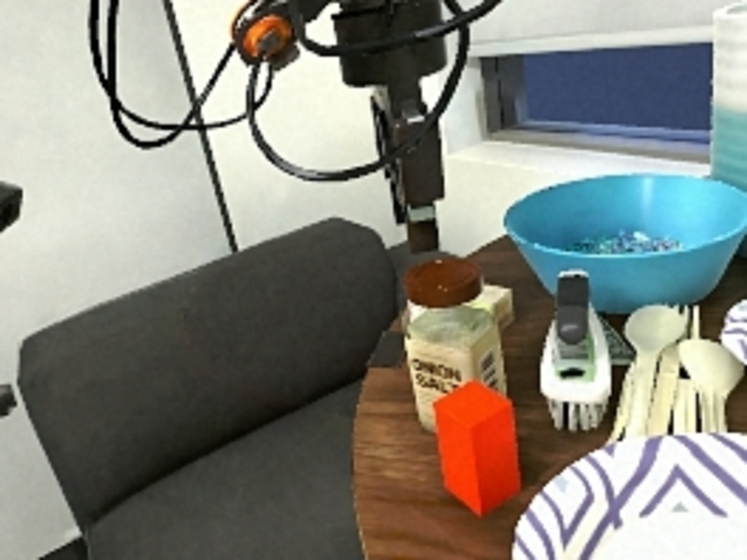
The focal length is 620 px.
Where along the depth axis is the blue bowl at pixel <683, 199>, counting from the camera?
roughly 52.8 cm
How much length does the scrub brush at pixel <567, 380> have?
roughly 10.2 cm
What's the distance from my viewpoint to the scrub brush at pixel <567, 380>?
roughly 37.4 cm
